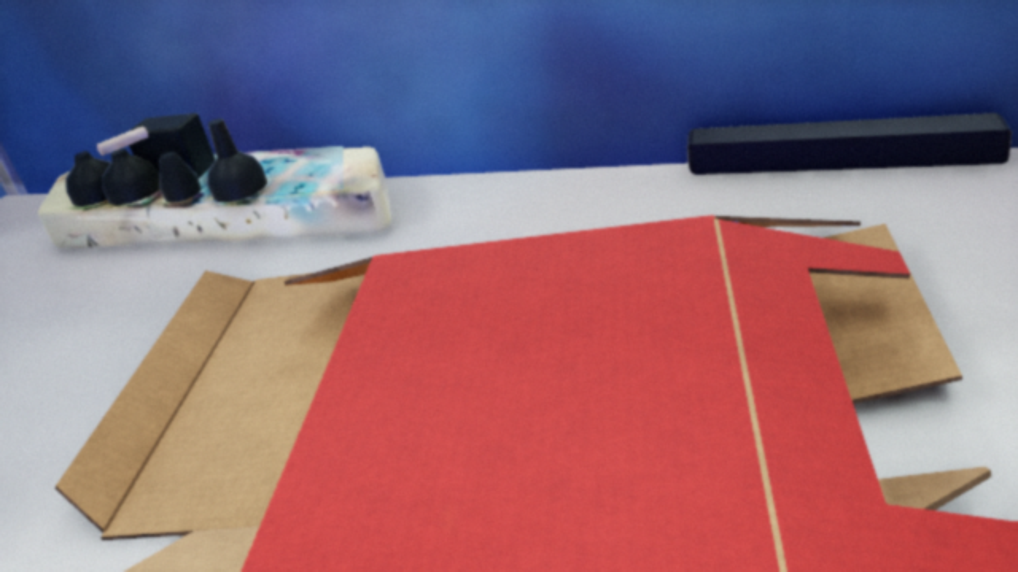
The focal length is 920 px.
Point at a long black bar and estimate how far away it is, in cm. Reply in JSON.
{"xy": [982, 145], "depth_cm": 53.5}
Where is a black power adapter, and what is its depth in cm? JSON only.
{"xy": [155, 167], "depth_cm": 66.4}
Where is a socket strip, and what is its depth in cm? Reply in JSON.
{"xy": [298, 207], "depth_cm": 61.5}
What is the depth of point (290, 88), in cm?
68.9
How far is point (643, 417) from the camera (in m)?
0.314
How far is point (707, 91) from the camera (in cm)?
59.8
